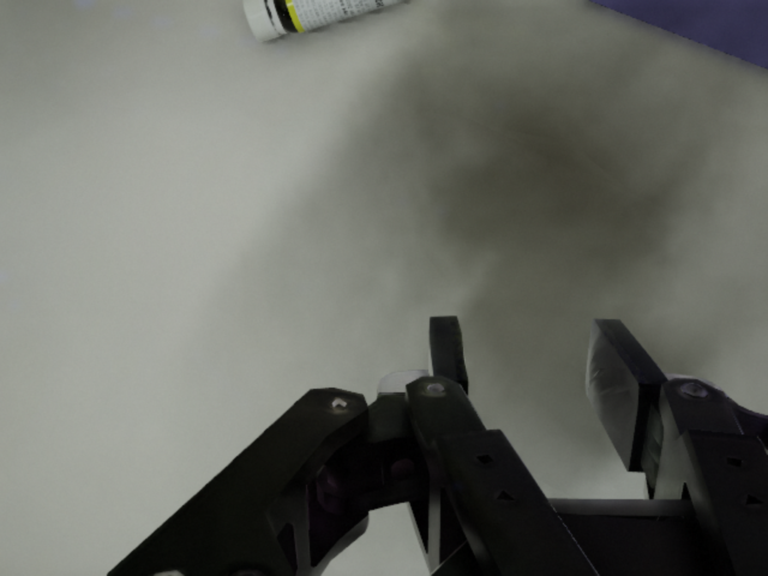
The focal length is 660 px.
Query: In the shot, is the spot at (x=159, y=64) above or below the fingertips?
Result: above
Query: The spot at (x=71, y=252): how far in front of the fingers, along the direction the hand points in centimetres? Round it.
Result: 13cm
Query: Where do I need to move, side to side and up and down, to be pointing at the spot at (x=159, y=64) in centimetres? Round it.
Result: left by 15cm / up by 7cm
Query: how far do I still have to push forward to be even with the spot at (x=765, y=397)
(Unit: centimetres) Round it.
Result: 6cm
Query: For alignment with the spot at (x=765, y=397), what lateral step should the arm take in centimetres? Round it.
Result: right by 10cm
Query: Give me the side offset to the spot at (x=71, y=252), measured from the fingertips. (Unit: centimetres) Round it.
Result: left by 19cm
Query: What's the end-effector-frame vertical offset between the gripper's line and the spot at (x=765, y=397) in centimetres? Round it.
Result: down by 5cm
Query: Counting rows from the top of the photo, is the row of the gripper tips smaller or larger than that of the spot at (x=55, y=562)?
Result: smaller
